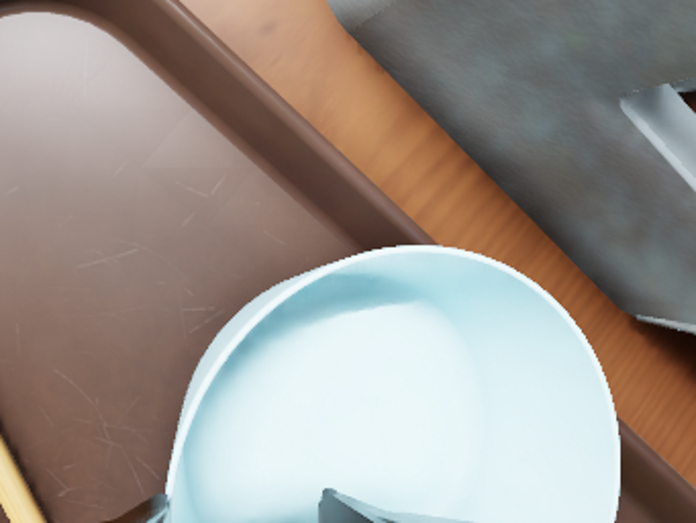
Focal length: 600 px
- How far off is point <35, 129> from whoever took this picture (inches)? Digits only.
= 5.9
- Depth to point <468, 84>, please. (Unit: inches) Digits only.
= 7.1
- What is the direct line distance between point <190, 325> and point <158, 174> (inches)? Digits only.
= 1.8
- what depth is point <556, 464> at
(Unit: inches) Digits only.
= 7.5
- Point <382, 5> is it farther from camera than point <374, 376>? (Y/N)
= N.
